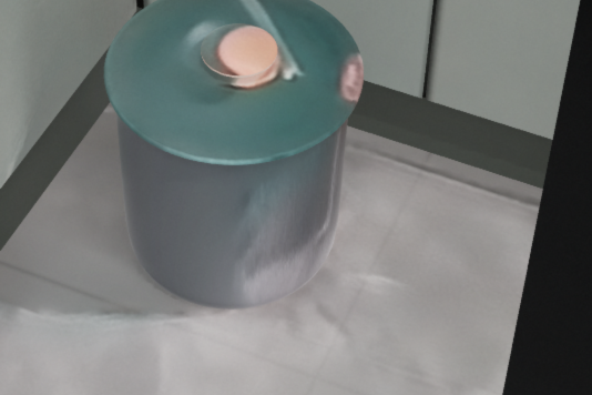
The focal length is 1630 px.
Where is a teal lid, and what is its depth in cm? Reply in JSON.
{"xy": [217, 50], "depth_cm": 181.8}
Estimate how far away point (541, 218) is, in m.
1.417
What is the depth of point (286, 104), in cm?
179.5
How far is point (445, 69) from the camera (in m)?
1.997
